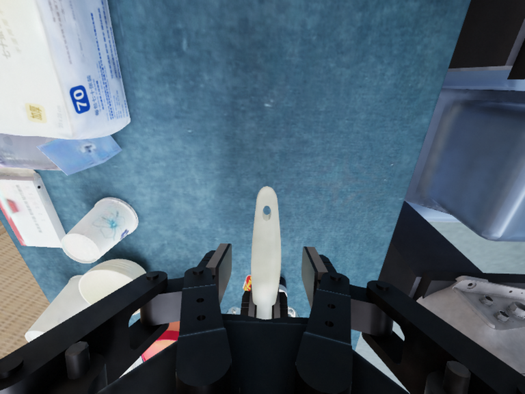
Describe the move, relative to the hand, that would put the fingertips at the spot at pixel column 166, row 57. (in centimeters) 13.1 centimetres left, 19.3 centimetres up, 18.1 centimetres forward
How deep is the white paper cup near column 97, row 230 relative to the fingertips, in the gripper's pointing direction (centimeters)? 17.9 centimetres
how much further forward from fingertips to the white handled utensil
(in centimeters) 2.7 centimetres
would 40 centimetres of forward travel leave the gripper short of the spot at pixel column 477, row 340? nope
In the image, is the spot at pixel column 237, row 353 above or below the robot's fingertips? below
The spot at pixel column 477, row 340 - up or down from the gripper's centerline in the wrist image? down
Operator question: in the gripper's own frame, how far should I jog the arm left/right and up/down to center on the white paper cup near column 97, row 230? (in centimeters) 24.8 centimetres left, 3.7 centimetres down
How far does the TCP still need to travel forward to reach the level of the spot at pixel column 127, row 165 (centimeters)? 22.6 centimetres
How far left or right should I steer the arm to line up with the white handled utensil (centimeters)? 0.5 centimetres left
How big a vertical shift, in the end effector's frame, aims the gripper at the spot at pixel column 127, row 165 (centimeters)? 5.5 centimetres up
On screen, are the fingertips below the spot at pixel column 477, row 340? nope
